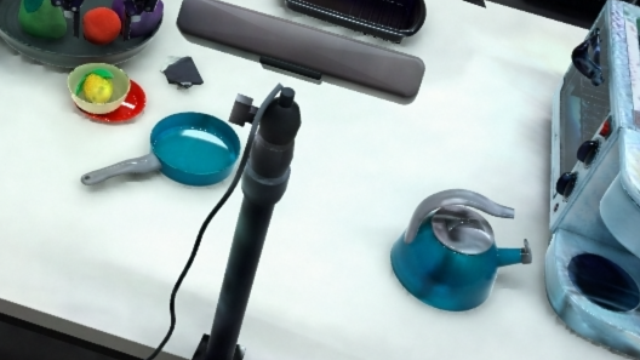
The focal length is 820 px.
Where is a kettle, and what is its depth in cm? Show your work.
Position in the image: (464, 234)
Opposite edges: (433, 215), (491, 244)
Span in pixels = sqrt((491 - 433)^2 + (244 - 215)^2) = 65 px
True span: about 7.0 cm
Distance from the camera = focal length * true span / span in pixels = 820 * 7.0 / 65 = 88.3 cm
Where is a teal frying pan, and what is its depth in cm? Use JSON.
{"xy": [212, 146], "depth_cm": 106.1}
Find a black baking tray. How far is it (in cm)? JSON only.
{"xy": [340, 1], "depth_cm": 138.0}
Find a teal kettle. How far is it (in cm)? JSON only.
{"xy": [415, 253], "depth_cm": 93.0}
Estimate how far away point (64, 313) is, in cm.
84.5
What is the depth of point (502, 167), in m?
1.142
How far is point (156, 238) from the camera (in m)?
0.940
